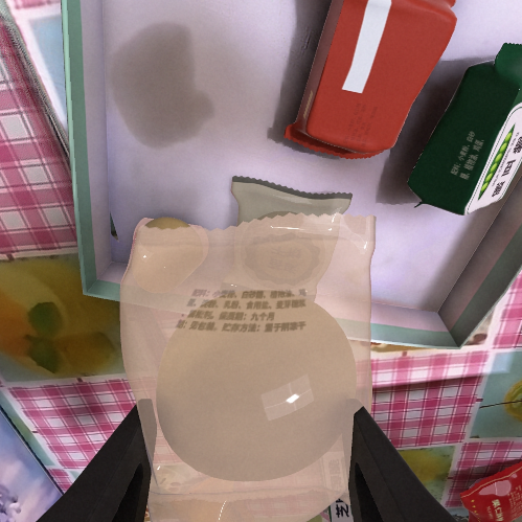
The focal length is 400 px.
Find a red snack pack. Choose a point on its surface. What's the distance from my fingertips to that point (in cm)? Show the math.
Where the fingertips would meet: pixel (249, 412), depth ≈ 11.3 cm
Red snack pack: pixel (371, 81), depth ≈ 16.4 cm
Ahead = object depth − fingertip depth = 16.4 − 11.3 = 5.1 cm
Right of the fingertips ≈ 5.0 cm
Down from the fingertips ≈ -11.4 cm
Distance = √(ahead² + right² + down²) = √(5.1² + 5.0² + (-11.4)²) = 13.5 cm
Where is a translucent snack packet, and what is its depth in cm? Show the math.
Location: (273, 382)
Edges: (126, 373), (371, 373)
Apparent size = 371 − 126 = 245 px
Real size ≈ 6.0 cm
Depth = focal length × real size ÷ apparent size = 400 × 6.0 ÷ 245 = 9.8 cm
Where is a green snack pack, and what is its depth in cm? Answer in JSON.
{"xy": [475, 140], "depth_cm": 17.0}
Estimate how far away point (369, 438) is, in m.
0.09
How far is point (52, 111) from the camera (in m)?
0.20
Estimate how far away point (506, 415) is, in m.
0.34
